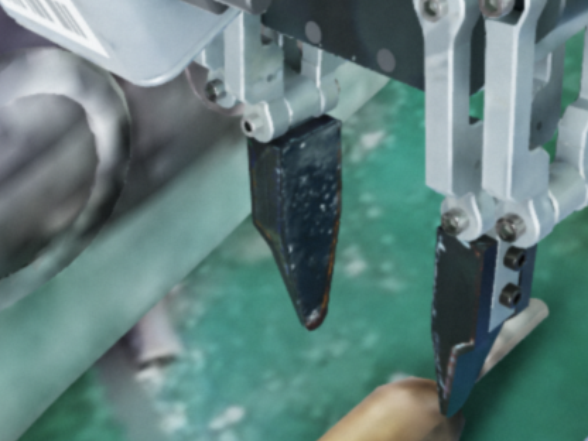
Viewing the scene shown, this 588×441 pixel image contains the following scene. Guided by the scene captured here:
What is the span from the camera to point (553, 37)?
0.526ft

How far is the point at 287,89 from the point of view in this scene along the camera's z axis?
8.74 inches

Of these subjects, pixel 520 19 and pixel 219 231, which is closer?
pixel 520 19

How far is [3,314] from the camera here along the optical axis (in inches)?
11.21

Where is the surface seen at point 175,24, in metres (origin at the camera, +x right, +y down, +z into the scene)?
(-0.016, -0.026, 0.130)

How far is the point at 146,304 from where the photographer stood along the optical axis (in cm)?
32.7

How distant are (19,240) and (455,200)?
0.473 feet

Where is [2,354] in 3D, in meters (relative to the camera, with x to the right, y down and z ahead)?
(-0.087, 0.040, 0.289)

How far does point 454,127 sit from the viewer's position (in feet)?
0.553

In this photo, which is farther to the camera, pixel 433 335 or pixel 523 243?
pixel 433 335

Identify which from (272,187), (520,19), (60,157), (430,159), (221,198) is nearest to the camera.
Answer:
(520,19)

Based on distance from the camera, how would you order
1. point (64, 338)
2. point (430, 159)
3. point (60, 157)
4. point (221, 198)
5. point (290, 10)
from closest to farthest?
point (430, 159) → point (290, 10) → point (60, 157) → point (64, 338) → point (221, 198)

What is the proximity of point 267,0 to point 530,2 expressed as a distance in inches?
1.95

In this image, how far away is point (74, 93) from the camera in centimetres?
26.5

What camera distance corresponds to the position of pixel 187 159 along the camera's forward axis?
320 mm

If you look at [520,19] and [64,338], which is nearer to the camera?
[520,19]

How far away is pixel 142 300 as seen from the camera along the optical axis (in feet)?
1.068

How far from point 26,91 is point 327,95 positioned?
0.262 feet

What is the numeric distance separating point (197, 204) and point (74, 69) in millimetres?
85

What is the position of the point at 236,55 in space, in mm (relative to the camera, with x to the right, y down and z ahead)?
(-12, -35, 204)

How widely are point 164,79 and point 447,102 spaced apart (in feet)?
0.180

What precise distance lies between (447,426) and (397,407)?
1.6 centimetres

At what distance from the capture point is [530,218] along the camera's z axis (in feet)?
0.565
